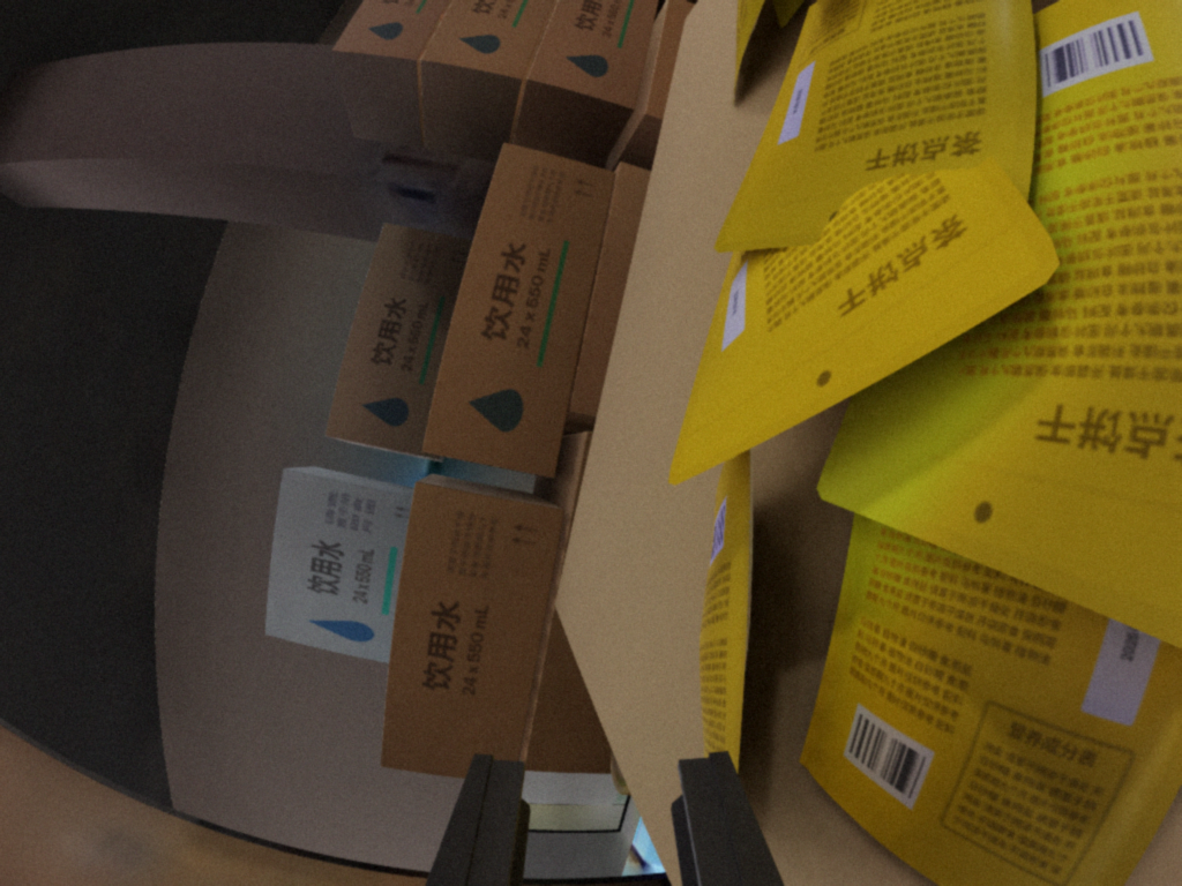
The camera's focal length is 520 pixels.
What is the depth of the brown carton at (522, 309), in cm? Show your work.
Real size ≈ 21.3 cm
Edges: (457, 296), (585, 322)
Size in the image = √((585 − 457)² + (322 − 296)²) = 131 px
Depth = focal length × real size ÷ size in the image = 520 × 21.3 ÷ 131 = 84.5 cm
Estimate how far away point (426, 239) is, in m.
1.371
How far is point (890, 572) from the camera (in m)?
0.160
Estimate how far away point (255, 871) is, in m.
0.508
